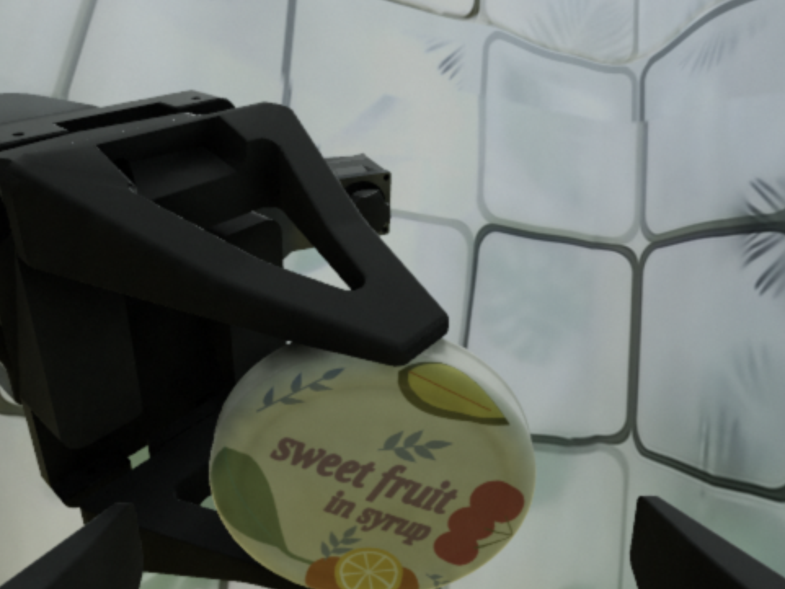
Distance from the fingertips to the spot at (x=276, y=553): 3 centimetres.
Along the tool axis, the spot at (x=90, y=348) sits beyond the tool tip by 4 centimetres.
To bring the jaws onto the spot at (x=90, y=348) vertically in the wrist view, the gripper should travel 1 centimetre up.
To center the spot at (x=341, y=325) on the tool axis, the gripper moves 1 centimetre to the left and 3 centimetres up.
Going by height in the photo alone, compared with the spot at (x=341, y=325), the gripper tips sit lower.
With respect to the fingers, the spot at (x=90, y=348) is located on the left.
